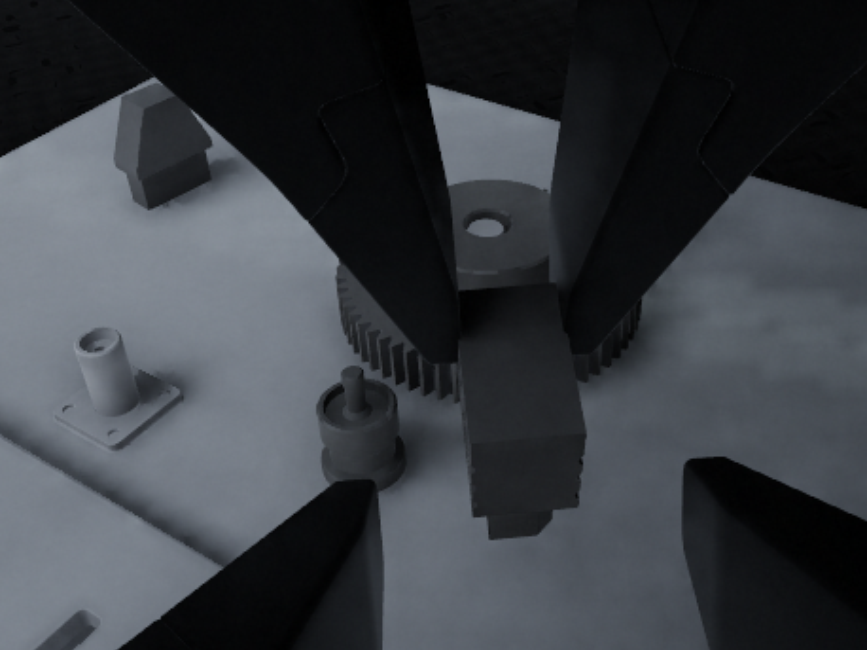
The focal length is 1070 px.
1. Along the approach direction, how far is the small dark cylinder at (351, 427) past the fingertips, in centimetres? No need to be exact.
~6 cm
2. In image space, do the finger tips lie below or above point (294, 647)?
above
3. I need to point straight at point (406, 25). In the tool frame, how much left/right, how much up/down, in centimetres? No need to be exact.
left: 1 cm, up: 5 cm
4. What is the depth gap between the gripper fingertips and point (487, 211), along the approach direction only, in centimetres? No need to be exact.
~11 cm
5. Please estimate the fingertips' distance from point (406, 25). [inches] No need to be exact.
~2 in
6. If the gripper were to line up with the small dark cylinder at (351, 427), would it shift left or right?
left
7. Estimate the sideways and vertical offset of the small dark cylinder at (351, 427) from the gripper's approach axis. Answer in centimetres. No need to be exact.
left: 2 cm, down: 2 cm
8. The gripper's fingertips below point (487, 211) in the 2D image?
yes
